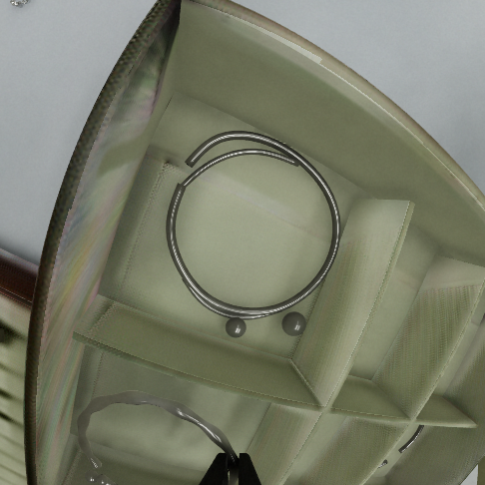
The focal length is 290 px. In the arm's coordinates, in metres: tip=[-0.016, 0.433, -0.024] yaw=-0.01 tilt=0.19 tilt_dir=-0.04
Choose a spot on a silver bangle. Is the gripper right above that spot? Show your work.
Silver bangle: pixel (224, 309)
Where the gripper would land: (221, 406)
Gap right in the image ~ 0.001 m
Gap up in the image ~ 0.050 m
Image right, in the arm's axes = (cos(yaw), sin(yaw)) = (cos(-0.01), sin(-0.01)) = (1.000, -0.010)
Image up, in the arm's axes = (-sin(yaw), cos(yaw)) = (0.010, 1.000)
Move = gap right * image right + gap up * image up = 0.001 * (1.000, -0.010) + 0.050 * (0.010, 1.000) = (0.002, 0.050) m
New position = tip + move = (-0.016, 0.433) + (0.002, 0.050) = (-0.014, 0.483) m
Length of the move = sqrt(0.002**2 + 0.050**2) = 0.050 m
Lined up (within 0.02 m)? 0.050 >= 0.02, so no
